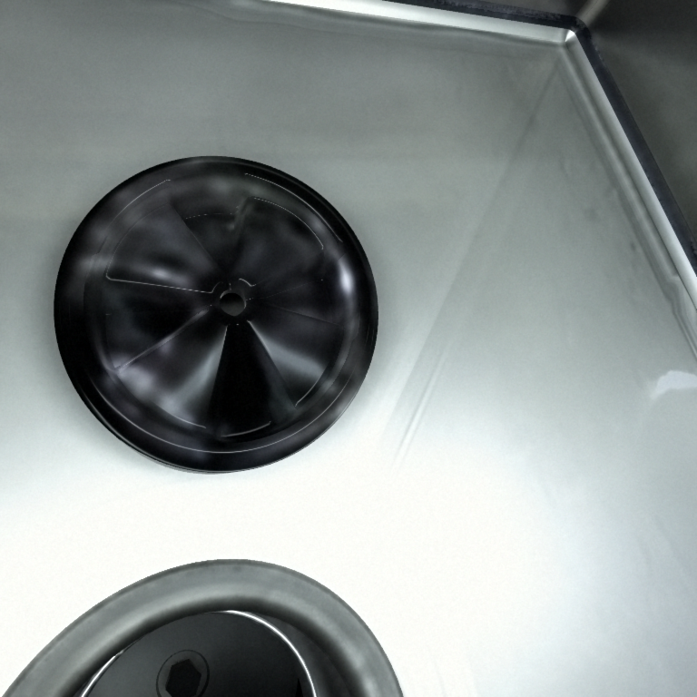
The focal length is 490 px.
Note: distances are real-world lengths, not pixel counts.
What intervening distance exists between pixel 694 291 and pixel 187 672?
0.30 metres

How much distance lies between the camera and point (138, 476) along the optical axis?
13.8 centimetres

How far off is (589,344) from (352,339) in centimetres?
12.3

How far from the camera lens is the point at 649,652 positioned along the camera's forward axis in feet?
0.57

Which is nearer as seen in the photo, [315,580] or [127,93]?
[315,580]

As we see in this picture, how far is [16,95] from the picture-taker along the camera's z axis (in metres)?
0.16

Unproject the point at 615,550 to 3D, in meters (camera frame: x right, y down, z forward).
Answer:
(0.100, 0.075, 0.182)

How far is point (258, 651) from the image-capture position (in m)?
0.24

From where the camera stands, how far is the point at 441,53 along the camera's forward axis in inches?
9.44

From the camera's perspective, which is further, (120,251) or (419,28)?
(419,28)

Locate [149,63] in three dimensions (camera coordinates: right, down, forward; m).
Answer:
(-0.073, -0.104, 0.179)

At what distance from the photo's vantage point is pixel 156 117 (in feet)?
0.57

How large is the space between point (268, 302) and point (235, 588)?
8.2 cm

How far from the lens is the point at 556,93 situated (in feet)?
0.86

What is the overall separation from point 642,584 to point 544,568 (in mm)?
42

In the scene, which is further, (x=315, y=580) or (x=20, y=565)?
(x=315, y=580)

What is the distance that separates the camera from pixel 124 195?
13.1cm

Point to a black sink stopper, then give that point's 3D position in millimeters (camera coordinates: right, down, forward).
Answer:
(142,355), at (-54, 2, 129)
